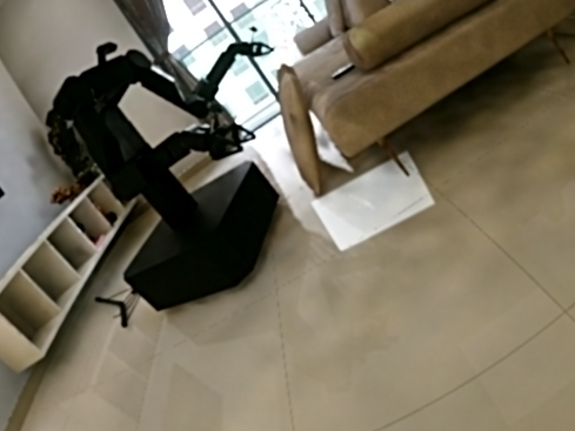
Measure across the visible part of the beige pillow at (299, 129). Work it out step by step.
Actual size ≈ 50.4 cm
Opposite edges: (286, 72), (315, 192)
Apparent size = √((315 − 286)² + (192 − 72)²) = 123 px
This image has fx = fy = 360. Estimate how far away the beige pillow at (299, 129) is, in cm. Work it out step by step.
Depth = focal length × actual size ÷ apparent size = 360 × 50.4 ÷ 123 = 147.5 cm
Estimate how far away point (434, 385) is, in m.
0.58
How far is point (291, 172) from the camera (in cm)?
191.5
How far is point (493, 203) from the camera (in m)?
0.88
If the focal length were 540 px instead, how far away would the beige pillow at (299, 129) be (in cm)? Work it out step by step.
Depth = focal length × actual size ÷ apparent size = 540 × 50.4 ÷ 123 = 221.3 cm
